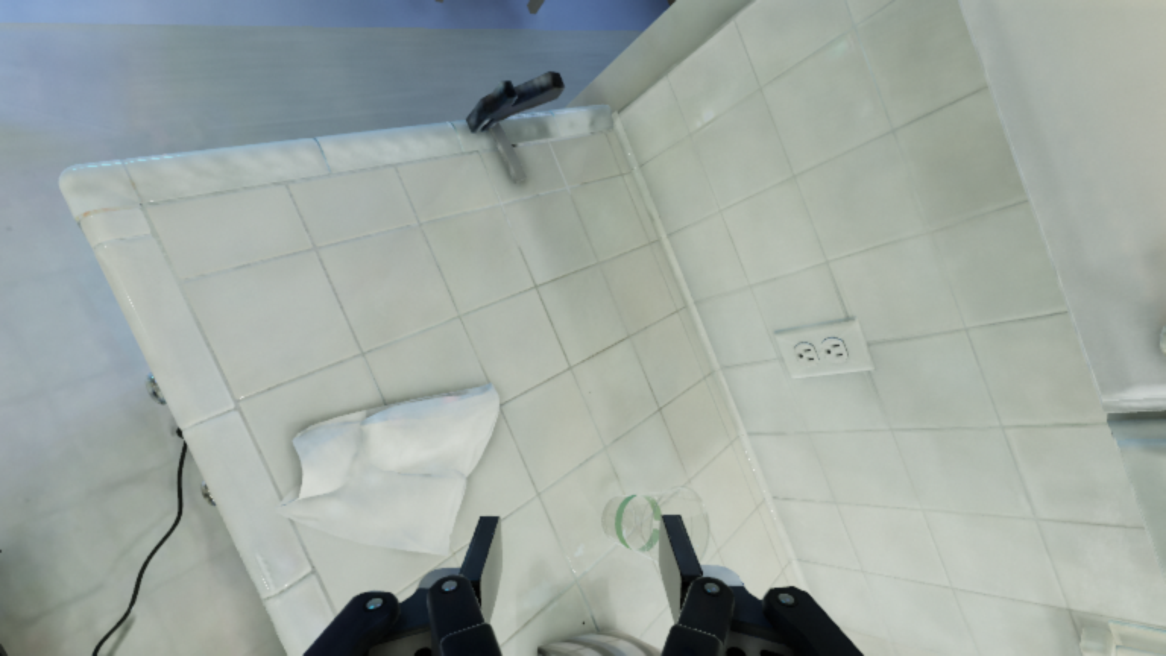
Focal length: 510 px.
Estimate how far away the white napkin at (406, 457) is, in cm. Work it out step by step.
Physical size ≈ 16.4 cm
Edges: (303, 430), (469, 474)
Size in the image = sqrt((469 - 303)^2 + (474 - 430)^2) = 172 px
Depth = focal length * physical size / size in the image = 510 * 16.4 / 172 = 48.6 cm
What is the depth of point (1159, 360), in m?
0.220
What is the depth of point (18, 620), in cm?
93.9
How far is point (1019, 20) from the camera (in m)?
0.215
